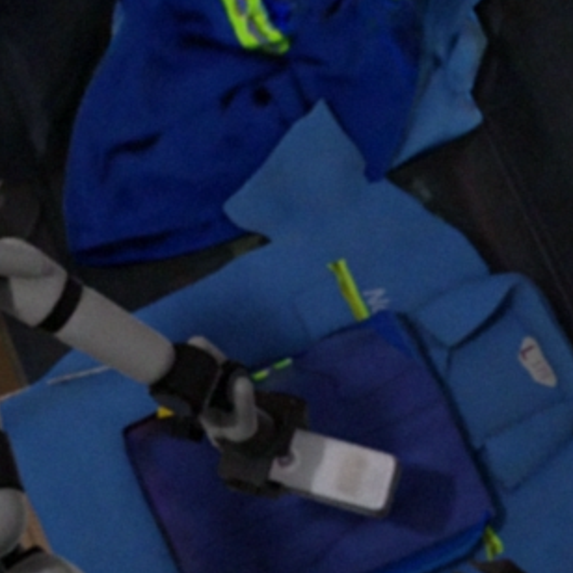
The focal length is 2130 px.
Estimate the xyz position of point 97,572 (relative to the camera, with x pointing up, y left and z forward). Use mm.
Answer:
(-347, 229, 2588)

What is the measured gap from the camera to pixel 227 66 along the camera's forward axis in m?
2.692

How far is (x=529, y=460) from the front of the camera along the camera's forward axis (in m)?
2.555

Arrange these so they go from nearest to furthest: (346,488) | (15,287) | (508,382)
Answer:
1. (15,287)
2. (346,488)
3. (508,382)

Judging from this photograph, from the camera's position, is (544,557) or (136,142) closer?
(544,557)

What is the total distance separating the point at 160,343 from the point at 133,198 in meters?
0.502

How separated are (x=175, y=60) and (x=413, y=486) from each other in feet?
2.073

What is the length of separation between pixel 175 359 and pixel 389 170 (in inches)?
22.28

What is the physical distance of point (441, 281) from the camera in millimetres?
2635

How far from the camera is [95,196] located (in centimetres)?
267.9

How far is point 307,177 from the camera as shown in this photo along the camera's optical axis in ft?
8.745

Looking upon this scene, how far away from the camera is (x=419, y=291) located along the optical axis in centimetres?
263.6

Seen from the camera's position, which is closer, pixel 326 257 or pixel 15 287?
pixel 15 287

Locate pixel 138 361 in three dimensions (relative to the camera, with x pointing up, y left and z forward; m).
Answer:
(-0.078, 0.153, 2.199)

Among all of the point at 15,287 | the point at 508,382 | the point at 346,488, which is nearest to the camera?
the point at 15,287

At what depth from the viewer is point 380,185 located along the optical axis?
8.750 ft

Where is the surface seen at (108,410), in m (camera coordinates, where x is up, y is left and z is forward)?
(-0.153, 0.220, 2.641)

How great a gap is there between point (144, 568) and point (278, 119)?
0.582m

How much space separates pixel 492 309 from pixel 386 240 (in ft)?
0.534

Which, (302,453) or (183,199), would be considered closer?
(302,453)

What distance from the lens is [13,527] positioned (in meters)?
1.989

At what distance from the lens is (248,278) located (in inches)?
104.81

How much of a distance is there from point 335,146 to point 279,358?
0.905ft
